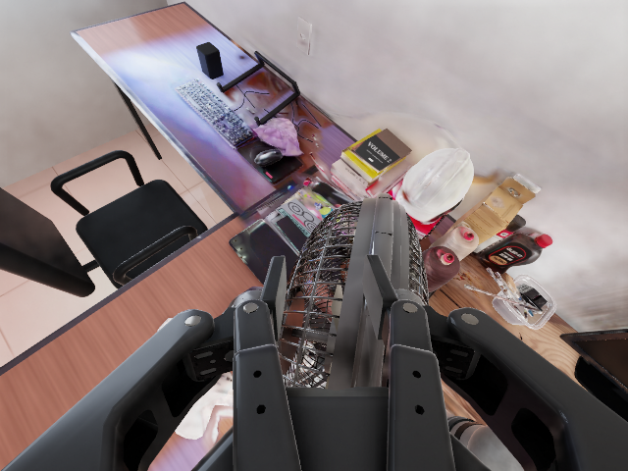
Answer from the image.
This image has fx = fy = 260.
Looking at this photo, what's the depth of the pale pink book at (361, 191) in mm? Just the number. 1015
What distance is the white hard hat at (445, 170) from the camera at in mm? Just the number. 801
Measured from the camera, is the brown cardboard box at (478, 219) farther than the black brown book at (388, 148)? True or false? False.
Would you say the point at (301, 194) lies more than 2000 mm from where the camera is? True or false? False.
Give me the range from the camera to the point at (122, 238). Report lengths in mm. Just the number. 1312
